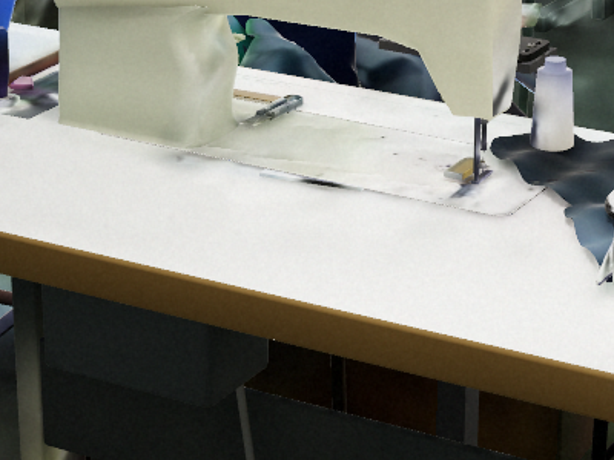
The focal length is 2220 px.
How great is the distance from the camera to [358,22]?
233.9cm

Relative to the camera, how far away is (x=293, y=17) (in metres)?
2.378

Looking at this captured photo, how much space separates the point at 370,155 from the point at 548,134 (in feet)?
0.647

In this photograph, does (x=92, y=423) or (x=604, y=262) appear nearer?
(x=604, y=262)

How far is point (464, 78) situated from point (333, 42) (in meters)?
0.674

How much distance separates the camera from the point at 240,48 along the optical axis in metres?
2.890

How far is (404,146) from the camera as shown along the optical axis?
2483 mm

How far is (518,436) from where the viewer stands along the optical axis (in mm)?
3371

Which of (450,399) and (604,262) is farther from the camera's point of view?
(450,399)

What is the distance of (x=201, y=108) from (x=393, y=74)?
716 millimetres

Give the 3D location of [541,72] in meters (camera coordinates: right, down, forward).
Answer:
(0.255, -0.171, 2.417)

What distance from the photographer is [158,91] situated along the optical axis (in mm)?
2476

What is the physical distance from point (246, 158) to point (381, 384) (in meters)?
1.039

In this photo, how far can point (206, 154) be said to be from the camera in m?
2.461

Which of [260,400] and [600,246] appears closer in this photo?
[600,246]

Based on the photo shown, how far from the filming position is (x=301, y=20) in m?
2.376

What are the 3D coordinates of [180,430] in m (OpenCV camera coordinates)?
(-0.145, 0.229, 2.538)
